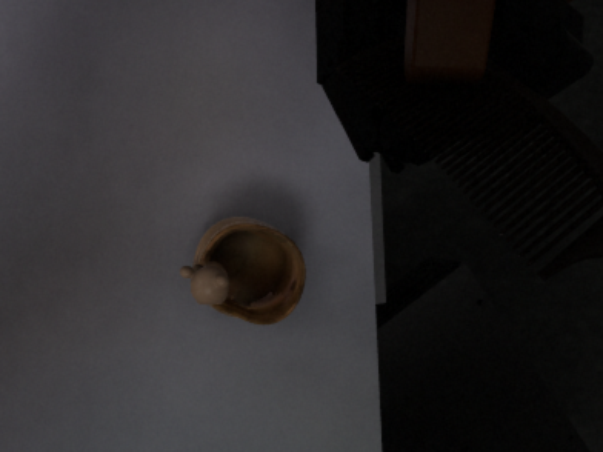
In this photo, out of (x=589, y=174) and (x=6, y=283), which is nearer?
(x=589, y=174)

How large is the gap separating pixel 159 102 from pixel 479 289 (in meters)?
0.51

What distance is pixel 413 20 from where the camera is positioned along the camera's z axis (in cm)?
13.8

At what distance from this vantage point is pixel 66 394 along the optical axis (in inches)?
15.38

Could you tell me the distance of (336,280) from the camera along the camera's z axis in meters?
0.41

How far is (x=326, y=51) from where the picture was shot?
21.4 centimetres

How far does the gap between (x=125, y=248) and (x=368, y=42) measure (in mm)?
275

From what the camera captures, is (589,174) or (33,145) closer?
(589,174)

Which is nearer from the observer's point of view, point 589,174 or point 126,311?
point 589,174

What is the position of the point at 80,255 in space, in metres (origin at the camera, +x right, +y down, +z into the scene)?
(-0.180, 0.022, 0.390)

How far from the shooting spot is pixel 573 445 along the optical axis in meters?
0.69

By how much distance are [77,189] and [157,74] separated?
0.388 feet

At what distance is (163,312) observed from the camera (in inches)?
15.68

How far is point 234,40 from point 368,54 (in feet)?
0.91

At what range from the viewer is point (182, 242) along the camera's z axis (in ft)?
1.31

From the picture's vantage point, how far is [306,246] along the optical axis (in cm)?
41.2

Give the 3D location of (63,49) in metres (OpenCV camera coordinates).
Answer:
(-0.202, -0.152, 0.387)
